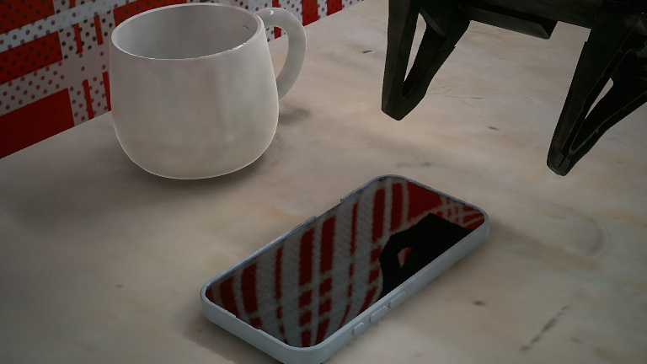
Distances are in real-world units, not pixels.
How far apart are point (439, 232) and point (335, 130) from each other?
149 mm

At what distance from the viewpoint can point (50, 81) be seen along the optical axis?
78.2cm

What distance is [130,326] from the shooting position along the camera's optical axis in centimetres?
53.1

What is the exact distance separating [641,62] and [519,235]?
0.355 ft

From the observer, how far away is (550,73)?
75.4 cm

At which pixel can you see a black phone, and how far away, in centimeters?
(333, 264), 54.8 centimeters

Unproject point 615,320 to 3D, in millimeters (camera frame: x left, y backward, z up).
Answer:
(-134, -517, -64)

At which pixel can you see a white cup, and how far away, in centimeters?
(184,66), 60.5 centimeters

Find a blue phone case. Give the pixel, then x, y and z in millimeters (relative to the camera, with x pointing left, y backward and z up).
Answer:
(225, 318), at (45, -515, -62)

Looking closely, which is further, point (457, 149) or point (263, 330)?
point (457, 149)

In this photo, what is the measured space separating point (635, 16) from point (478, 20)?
0.132 m

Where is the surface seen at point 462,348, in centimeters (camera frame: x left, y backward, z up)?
(-6.2, -50.5, -7.4)

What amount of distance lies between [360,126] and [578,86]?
0.669 feet

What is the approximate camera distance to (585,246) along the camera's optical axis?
571 mm

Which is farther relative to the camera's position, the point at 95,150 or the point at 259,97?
the point at 95,150

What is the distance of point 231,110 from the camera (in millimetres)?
622

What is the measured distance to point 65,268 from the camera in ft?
1.895

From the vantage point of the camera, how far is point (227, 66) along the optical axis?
0.613 metres

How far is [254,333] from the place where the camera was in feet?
1.652

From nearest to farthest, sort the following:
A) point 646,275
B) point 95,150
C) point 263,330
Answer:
point 263,330
point 646,275
point 95,150
